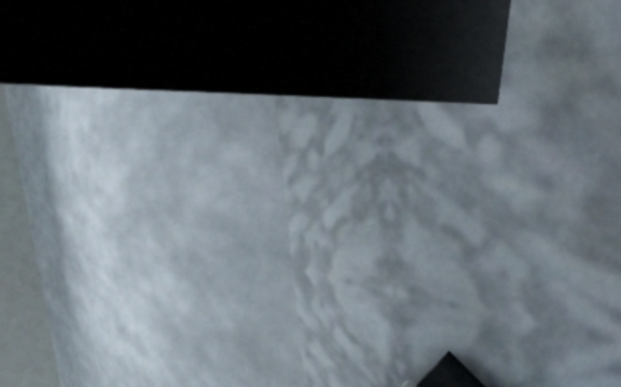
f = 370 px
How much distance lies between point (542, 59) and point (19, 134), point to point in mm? approx. 1899 mm
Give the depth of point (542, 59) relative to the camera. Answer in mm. approx. 290 mm
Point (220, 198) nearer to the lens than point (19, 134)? yes
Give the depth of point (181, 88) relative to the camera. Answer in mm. approx. 83 mm
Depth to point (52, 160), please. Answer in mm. approx. 1307 mm
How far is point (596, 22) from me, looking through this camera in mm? approx. 263 mm
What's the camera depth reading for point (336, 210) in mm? approx. 467 mm
